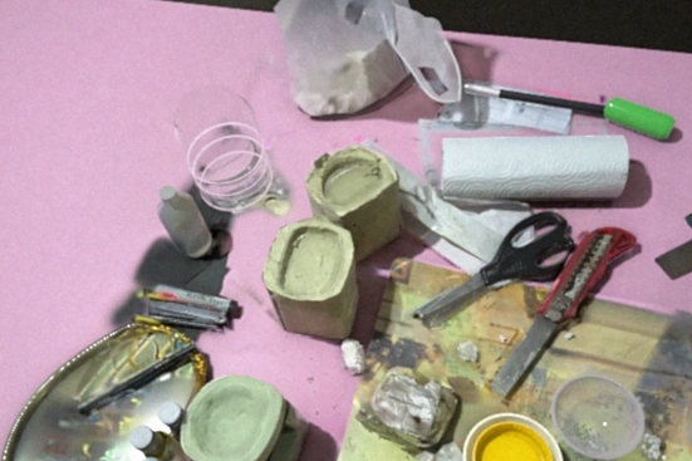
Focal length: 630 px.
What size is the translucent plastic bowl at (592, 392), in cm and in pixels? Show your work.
Physical span ≈ 7.5 cm
Edge pixels: (551, 417), (644, 417)
Apparent span = 644 - 551 = 93 px
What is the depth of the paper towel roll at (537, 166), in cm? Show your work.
Physical span ≈ 18.3 cm
Edge pixels: (442, 166), (627, 166)
Apparent span = 627 - 442 = 185 px
Depth = focal length × physical span / apparent span = 630 × 18.3 / 185 = 62.3 cm
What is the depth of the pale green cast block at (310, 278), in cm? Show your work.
Physical span ≈ 12.4 cm
Edge pixels: (305, 335), (317, 217)
Apparent span = √((317 - 305)² + (335 - 217)²) = 119 px
Depth = focal length × physical span / apparent span = 630 × 12.4 / 119 = 65.6 cm
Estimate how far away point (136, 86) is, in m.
0.880
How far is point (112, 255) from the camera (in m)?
0.743
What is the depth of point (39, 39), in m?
0.963
